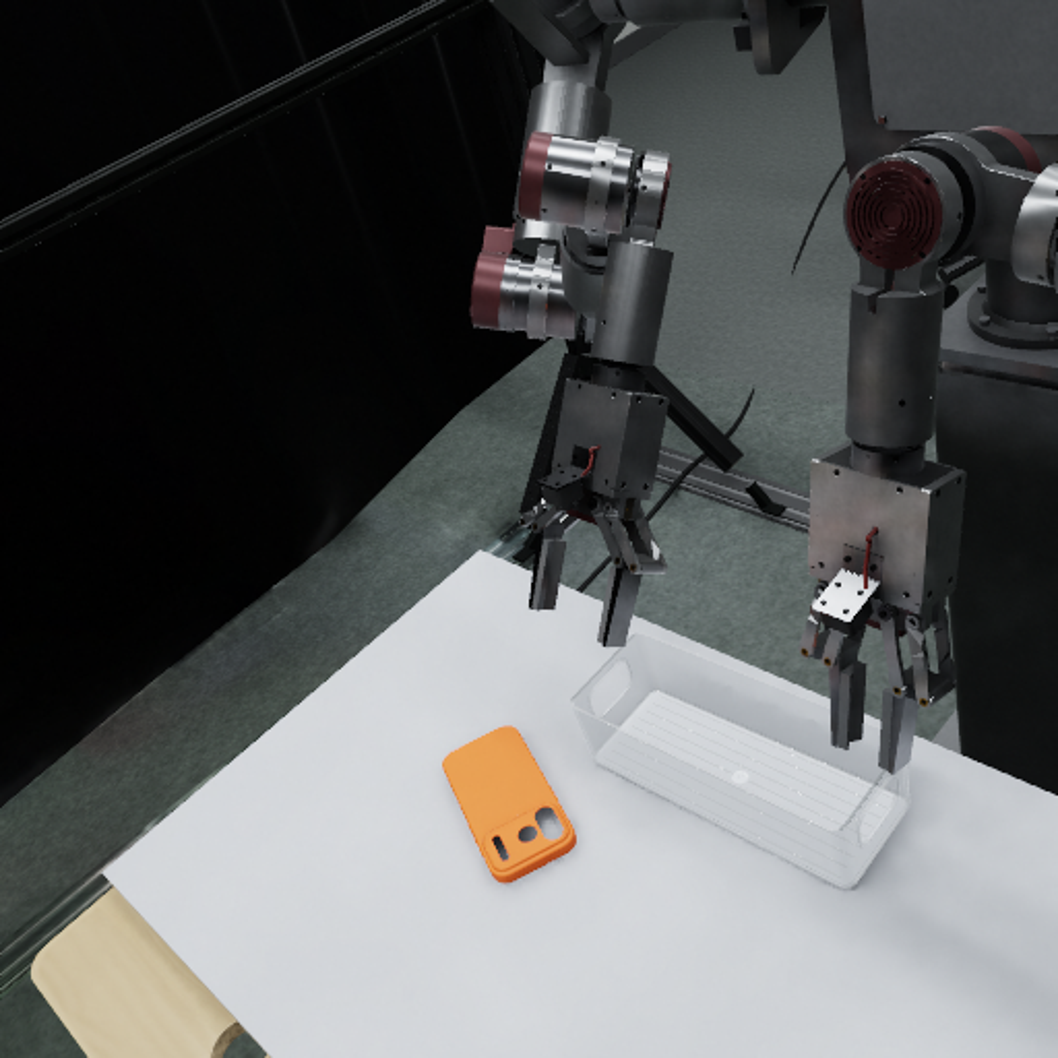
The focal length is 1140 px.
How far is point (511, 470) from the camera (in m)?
2.60
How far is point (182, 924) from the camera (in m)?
0.97
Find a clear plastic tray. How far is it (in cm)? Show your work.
Location: (678, 749)
Edge pixels: (593, 673), (896, 825)
Span in the image = √((896 − 593)² + (825 − 673)²) = 339 px
Physical span ≈ 26.9 cm
Distance = focal length × physical span ÷ span in the image = 1140 × 26.9 ÷ 339 = 90.5 cm
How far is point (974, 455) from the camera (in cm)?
107.1
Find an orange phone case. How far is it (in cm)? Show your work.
Location: (519, 786)
Edge pixels: (467, 824), (549, 783)
Span in the image = √((549 − 467)² + (824 − 783)²) = 92 px
Physical span ≈ 7.7 cm
Distance = focal length × physical span ÷ span in the image = 1140 × 7.7 ÷ 92 = 95.4 cm
